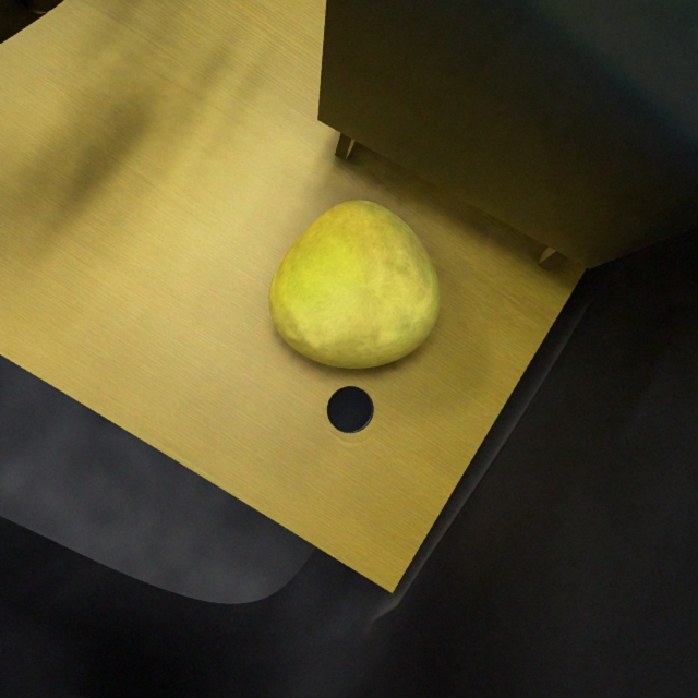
Operator: Guess how far pixel (528, 195) is from the lens. (in centimetres) Roughly is fine.
Robot: About 56cm
Operator: Guess how far pixel (591, 77) is from the lens. (in centimetres) Roughly is fine.
Robot: About 38cm
Operator: Guess how far pixel (440, 69) is from the lens. (in centimetres) Roughly is fine.
Robot: About 45cm
Operator: Guess how far pixel (361, 58) is from the lens. (in centimetres) Roughly is fine.
Robot: About 48cm
Operator: Guess how far pixel (611, 231) is from the lens. (in centimetres) Roughly is fine.
Robot: About 55cm
Operator: Guess how far pixel (601, 56) is from the lens. (in centimetres) Roughly is fine.
Robot: About 36cm
